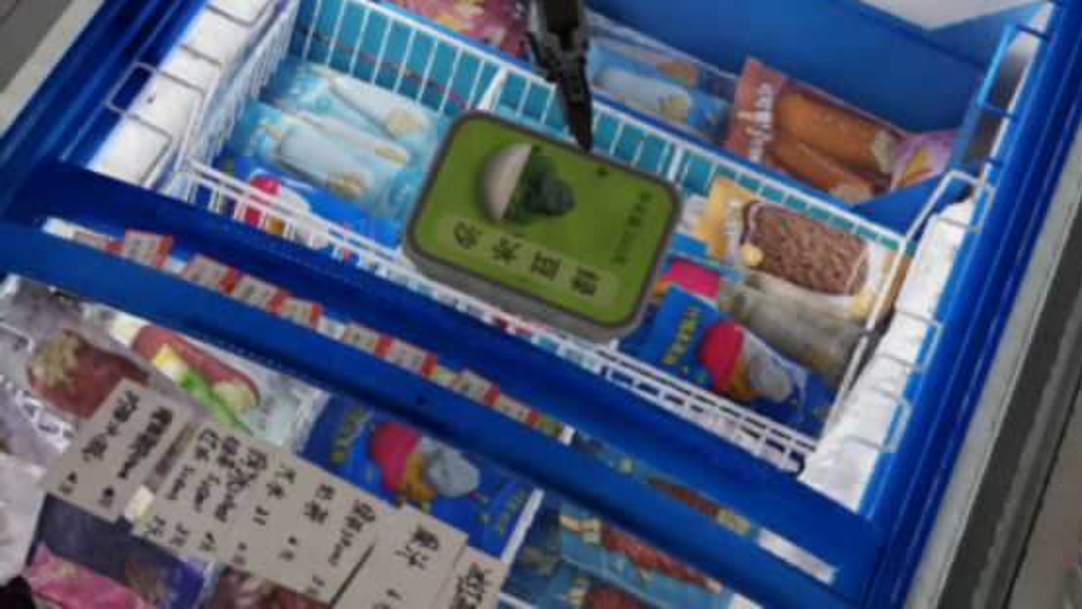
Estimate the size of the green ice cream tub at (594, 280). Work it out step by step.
Actual size ~ 18.4 cm
Opposite edges: (422, 179), (659, 272)
Size in pixels = sqrt((659 - 422)**2 + (272 - 179)**2) = 255 px
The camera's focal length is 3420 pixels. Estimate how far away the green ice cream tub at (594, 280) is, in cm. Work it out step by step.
Depth = focal length * actual size / size in pixels = 3420 * 18.4 / 255 = 246.8 cm
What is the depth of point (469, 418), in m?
2.429
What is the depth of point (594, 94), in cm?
298.9
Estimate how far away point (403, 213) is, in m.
2.930
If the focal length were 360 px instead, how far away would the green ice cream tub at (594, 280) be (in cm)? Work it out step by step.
Depth = focal length * actual size / size in pixels = 360 * 18.4 / 255 = 26.0 cm
